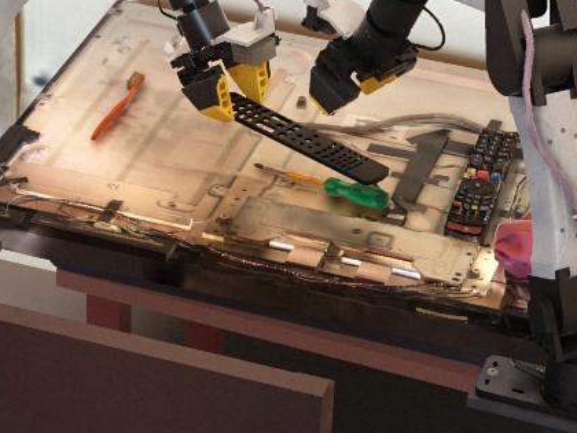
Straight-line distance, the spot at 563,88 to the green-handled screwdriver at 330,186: 0.51 m.
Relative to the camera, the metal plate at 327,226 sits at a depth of 2.77 m.
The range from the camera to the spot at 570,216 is 2.39 m.
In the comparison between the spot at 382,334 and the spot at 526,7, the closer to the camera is the spot at 526,7.
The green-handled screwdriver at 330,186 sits 2.84 m from the camera.
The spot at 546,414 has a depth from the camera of 2.46 m.
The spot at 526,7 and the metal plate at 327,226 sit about 0.51 m from each other.
